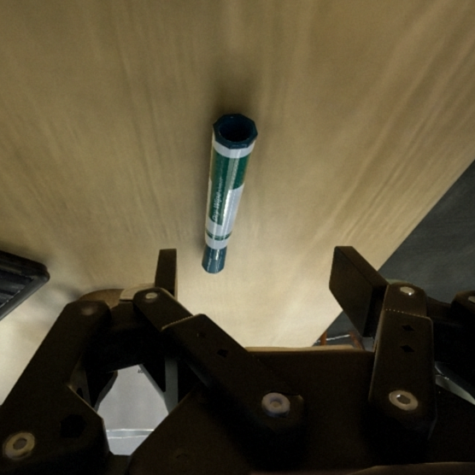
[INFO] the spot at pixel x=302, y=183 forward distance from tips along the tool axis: 0.06 m.
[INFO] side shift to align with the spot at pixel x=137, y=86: 0.05 m to the left.
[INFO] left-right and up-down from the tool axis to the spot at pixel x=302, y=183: 0.04 m to the right; 0.02 m up.
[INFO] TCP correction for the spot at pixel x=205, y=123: 0.02 m to the left; 0.06 m up.
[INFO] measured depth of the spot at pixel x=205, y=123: 0.18 m.
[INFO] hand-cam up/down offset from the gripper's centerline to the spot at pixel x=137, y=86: 0.07 m up.
